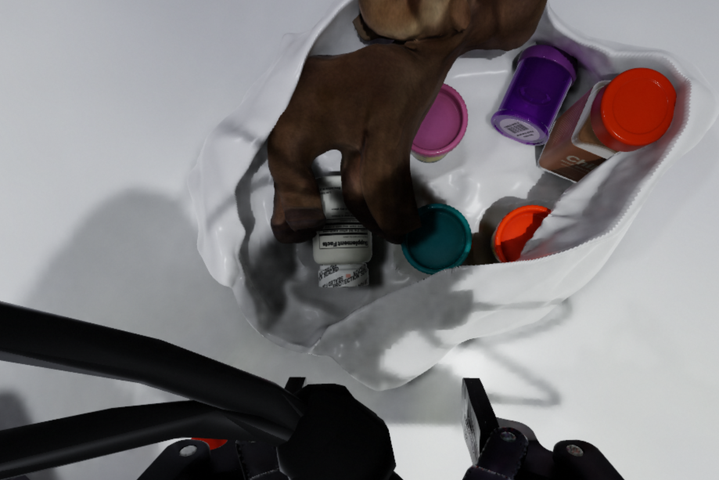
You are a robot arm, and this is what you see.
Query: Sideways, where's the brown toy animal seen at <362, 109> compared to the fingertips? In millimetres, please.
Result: Approximately 15 millimetres to the left.
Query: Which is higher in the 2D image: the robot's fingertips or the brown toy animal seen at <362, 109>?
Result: The brown toy animal seen at <362, 109> is higher in the 2D image.
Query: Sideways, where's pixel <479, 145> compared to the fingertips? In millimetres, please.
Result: Approximately 73 millimetres to the right.
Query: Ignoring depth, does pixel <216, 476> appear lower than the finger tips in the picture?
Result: Yes.
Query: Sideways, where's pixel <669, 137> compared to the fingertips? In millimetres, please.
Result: Approximately 157 millimetres to the right.
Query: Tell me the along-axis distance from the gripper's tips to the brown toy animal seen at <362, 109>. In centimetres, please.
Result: That'd be 11 centimetres.
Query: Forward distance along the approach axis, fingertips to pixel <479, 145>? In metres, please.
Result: 0.20 metres from the fingertips.
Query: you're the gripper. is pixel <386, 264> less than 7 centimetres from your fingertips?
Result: no
